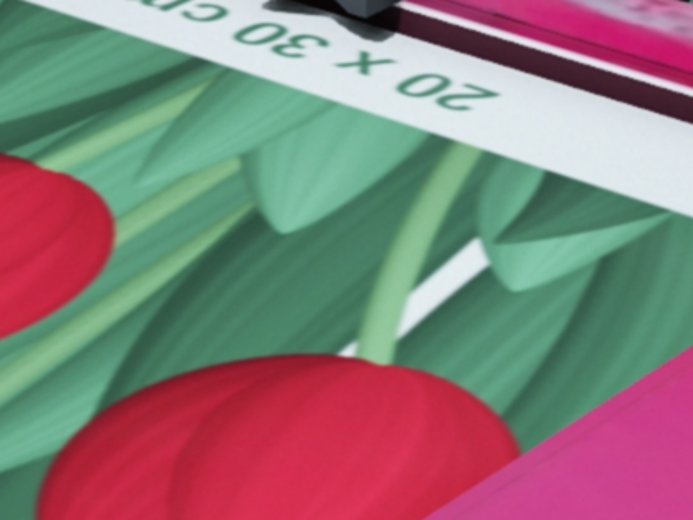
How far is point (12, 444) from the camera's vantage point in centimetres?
41.6

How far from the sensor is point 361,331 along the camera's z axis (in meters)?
0.443

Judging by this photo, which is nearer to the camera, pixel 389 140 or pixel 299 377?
pixel 299 377

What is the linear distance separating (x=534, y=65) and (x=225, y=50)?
1.69 inches

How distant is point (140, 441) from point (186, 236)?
0.175 feet

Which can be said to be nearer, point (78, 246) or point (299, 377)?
point (299, 377)

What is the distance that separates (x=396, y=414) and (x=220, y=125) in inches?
3.28

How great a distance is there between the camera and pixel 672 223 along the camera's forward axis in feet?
1.550

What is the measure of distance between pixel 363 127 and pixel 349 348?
0.211 feet

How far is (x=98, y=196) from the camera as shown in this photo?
1.561 feet

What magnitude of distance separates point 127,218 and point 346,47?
64 millimetres

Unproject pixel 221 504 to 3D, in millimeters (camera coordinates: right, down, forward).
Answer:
(-13, 26, 405)

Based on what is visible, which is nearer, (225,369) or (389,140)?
(225,369)

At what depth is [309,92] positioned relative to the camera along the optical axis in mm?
508

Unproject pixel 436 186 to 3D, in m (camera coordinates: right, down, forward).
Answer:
(0.011, -0.009, 0.481)

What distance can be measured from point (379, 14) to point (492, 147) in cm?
4.3

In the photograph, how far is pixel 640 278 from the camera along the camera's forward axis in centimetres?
45.8

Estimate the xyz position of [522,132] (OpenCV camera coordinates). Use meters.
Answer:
(0.023, -0.017, 0.497)

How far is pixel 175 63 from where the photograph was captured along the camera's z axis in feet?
1.691

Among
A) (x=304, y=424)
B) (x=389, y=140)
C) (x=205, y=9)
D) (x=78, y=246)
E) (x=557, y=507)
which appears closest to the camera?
(x=557, y=507)

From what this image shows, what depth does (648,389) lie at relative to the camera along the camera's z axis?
1.377ft

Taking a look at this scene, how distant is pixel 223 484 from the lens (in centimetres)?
40.9

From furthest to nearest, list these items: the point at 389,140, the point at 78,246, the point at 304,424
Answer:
the point at 389,140
the point at 78,246
the point at 304,424
